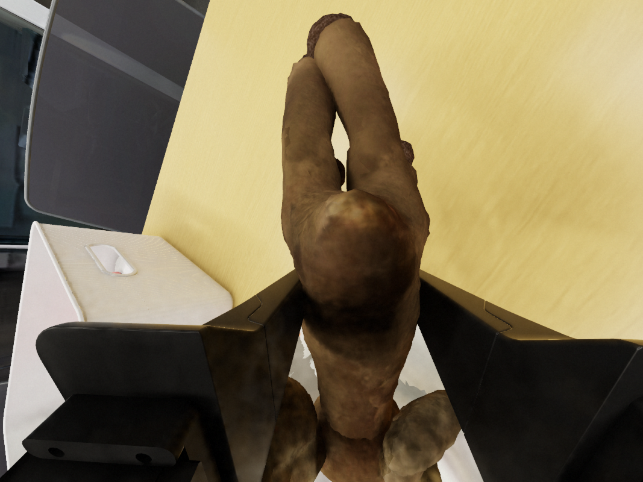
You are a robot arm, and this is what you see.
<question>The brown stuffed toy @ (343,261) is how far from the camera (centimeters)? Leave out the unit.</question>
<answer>5.4</answer>
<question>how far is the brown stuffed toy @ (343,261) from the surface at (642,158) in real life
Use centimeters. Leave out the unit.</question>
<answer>23.4</answer>
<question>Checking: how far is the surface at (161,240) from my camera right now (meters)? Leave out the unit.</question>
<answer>0.451</answer>
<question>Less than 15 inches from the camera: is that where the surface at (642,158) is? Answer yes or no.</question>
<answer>yes</answer>
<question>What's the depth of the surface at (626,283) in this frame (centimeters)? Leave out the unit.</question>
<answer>15.5</answer>
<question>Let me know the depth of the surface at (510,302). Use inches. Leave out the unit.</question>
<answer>7.3</answer>
